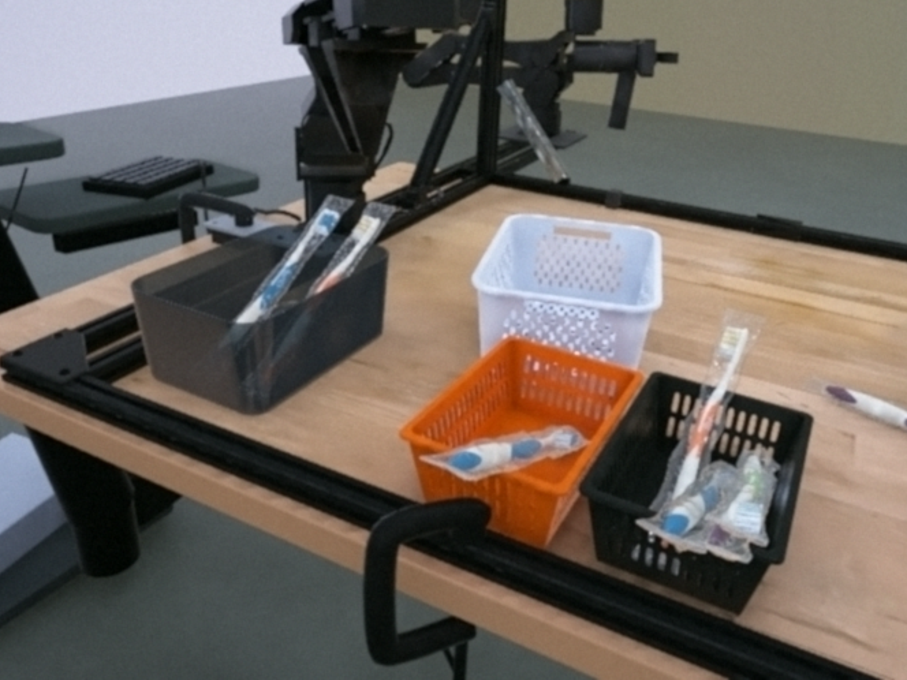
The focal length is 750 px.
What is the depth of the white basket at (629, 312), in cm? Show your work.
Real span ≈ 14.8 cm
Edge pixels: (472, 283), (661, 298)
Apparent span = √((661 - 472)² + (298 - 283)²) = 190 px
Depth = focal length × real span / apparent span = 750 × 14.8 / 190 = 58.4 cm
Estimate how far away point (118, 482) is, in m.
1.27
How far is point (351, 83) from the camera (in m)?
0.46
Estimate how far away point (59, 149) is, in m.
1.05
